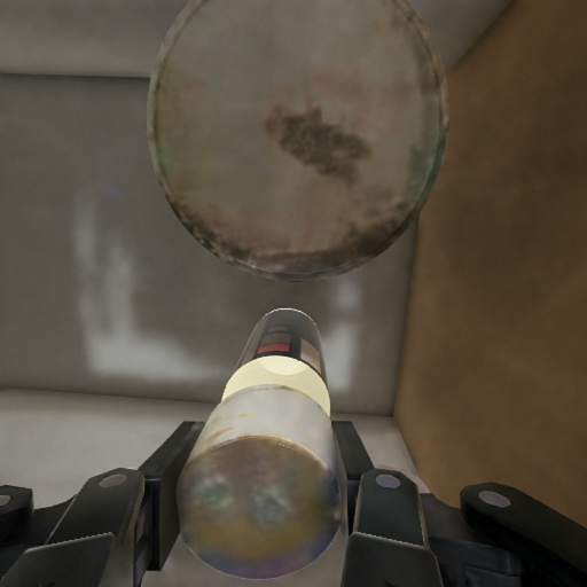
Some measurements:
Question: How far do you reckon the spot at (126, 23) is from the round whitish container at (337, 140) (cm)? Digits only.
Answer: 14.8

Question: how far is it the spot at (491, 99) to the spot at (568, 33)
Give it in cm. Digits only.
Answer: 4.1

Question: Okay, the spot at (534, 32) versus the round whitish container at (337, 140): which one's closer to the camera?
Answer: round whitish container at (337, 140)

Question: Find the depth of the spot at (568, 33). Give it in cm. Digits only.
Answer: 9.7

